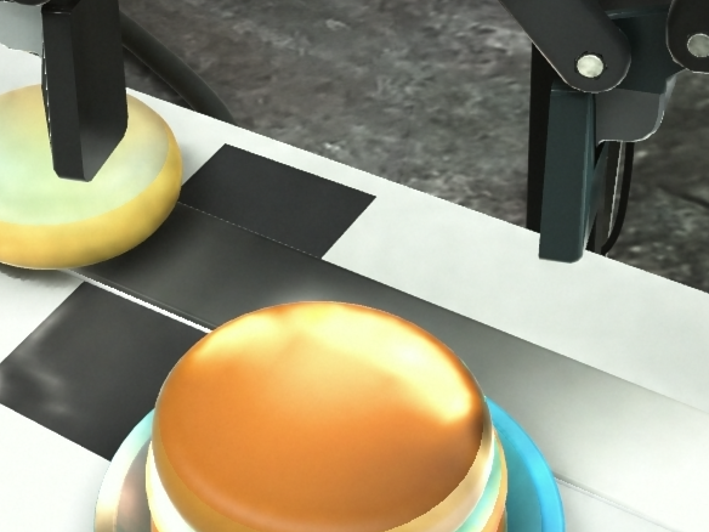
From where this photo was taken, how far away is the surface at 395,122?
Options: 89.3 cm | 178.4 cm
178.4 cm
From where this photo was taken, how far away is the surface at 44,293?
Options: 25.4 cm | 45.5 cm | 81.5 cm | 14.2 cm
45.5 cm
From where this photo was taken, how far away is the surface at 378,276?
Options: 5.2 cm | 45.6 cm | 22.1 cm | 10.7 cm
45.6 cm
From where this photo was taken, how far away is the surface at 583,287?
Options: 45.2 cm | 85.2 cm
45.2 cm
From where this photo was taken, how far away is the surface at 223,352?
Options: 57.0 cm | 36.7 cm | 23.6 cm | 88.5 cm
36.7 cm
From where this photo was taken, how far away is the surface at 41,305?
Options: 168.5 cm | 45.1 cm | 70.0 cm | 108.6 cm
45.1 cm
